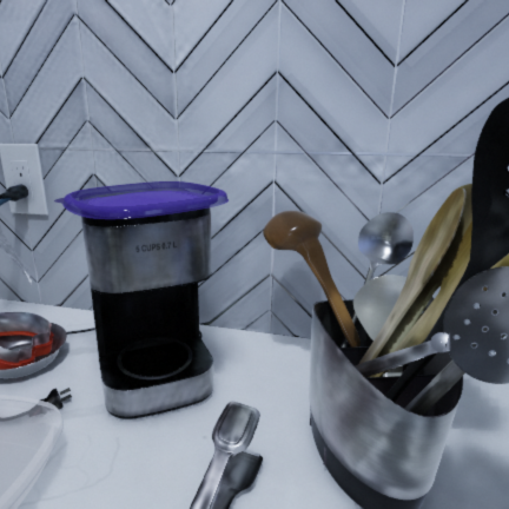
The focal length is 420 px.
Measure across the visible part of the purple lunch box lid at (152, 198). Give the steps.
Real size ~ 17.0 cm
Endpoints: (64, 207), (224, 191)
Apparent size = sqrt((224 - 64)**2 + (207 - 191)**2) = 161 px
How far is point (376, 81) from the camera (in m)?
0.535
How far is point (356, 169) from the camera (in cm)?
57.6
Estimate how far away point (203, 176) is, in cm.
63.9
